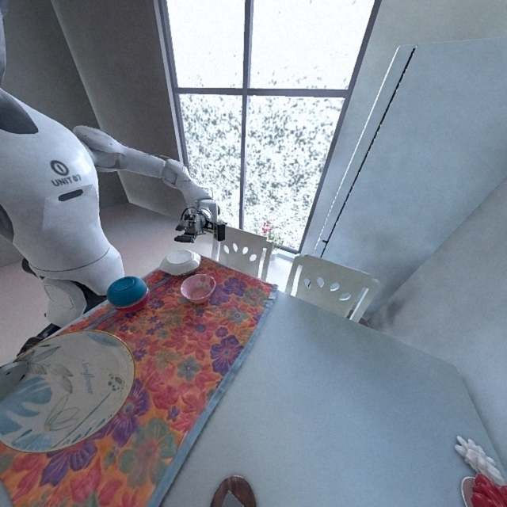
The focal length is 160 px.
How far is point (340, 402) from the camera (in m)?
0.47
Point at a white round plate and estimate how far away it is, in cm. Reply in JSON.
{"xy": [53, 388], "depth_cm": 30.8}
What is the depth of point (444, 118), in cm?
66.4
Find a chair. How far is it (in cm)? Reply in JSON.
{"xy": [341, 276], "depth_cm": 72.6}
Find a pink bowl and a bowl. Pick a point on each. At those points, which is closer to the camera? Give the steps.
Pink bowl: pixel (205, 285), depth: about 73.8 cm
Bowl: pixel (127, 295), depth: about 55.9 cm
Compare the depths: 55.9 < 73.8
Answer: bowl
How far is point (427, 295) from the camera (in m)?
0.83
